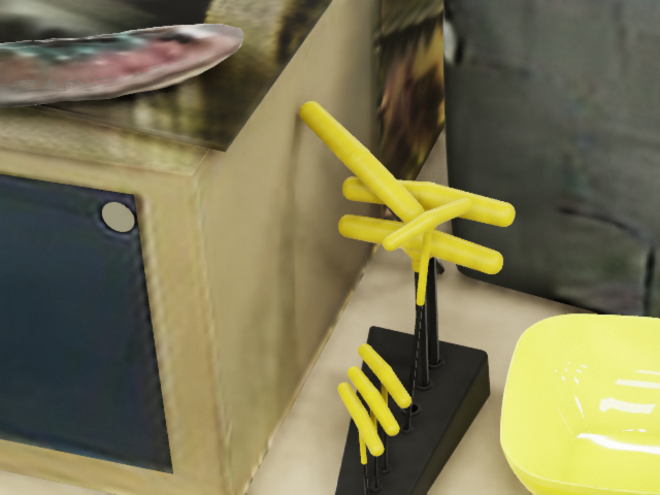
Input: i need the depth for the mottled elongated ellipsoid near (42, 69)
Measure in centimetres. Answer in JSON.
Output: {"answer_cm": 120}
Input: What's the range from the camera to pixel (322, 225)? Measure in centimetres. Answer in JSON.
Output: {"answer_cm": 144}
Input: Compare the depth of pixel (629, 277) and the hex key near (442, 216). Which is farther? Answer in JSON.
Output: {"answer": "pixel (629, 277)"}
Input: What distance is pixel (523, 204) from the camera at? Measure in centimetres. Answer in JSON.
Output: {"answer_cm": 150}
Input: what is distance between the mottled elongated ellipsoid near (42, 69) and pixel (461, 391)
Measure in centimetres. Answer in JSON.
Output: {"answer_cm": 42}
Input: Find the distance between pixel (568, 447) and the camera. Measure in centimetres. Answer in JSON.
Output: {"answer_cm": 138}
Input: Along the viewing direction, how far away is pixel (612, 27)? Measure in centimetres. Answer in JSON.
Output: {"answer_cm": 139}
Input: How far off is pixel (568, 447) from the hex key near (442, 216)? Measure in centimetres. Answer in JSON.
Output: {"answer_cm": 24}
